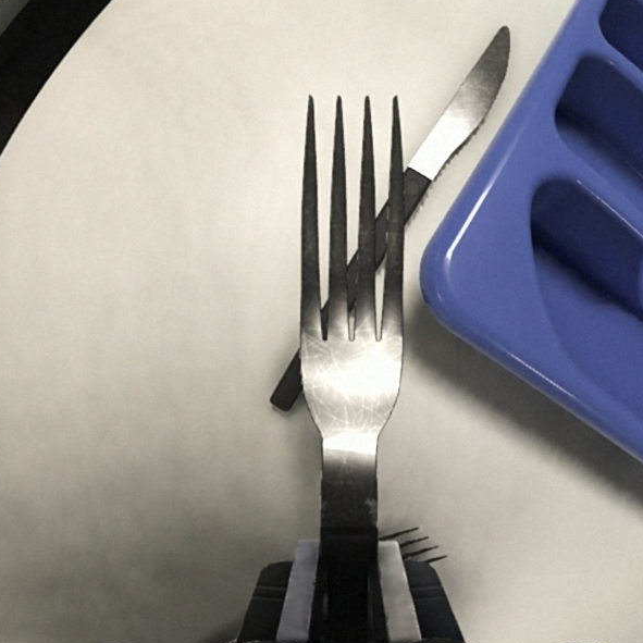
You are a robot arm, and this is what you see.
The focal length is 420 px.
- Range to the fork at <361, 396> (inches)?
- It's about 3in away.
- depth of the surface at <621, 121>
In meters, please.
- The camera is 0.14m from the surface at <621, 121>.
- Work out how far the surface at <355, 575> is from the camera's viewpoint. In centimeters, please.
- The camera is 7cm from the surface at <355, 575>.
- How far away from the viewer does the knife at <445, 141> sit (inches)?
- That's 6in.
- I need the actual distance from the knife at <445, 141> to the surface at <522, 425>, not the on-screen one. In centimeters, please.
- Looks like 13cm.
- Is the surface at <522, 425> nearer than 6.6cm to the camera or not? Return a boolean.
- false
